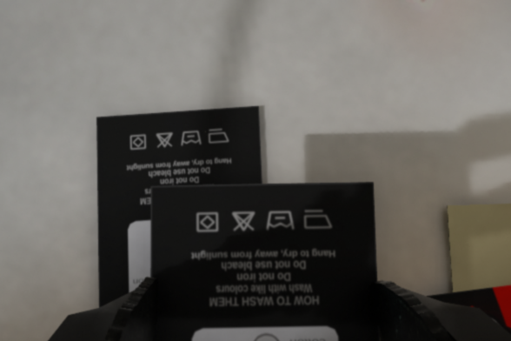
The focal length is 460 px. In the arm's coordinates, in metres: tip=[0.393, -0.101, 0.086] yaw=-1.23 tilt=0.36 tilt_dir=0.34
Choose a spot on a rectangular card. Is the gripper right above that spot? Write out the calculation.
Rectangular card: pixel (491, 242)
Where the gripper would land: (256, 285)
Gap right in the picture ≈ 0.093 m
Gap up in the picture ≈ 0.016 m
Picture right, in the arm's axes = (cos(yaw), sin(yaw)) = (cos(-1.23), sin(-1.23)) = (0.334, -0.942)
Picture up, in the arm's axes = (-sin(yaw), cos(yaw)) = (0.942, 0.334)
Move = gap right × picture right + gap up × picture up = 0.093 × (0.334, -0.942) + 0.016 × (0.942, 0.334) = (0.046, -0.082) m
Target = tip + move = (0.393, -0.101) + (0.046, -0.082) = (0.439, -0.183) m
Length of the move = √(0.046² + (-0.082)²) = 0.094 m
Lined up (within 0.02 m)? 0.094 ≥ 0.02, so no
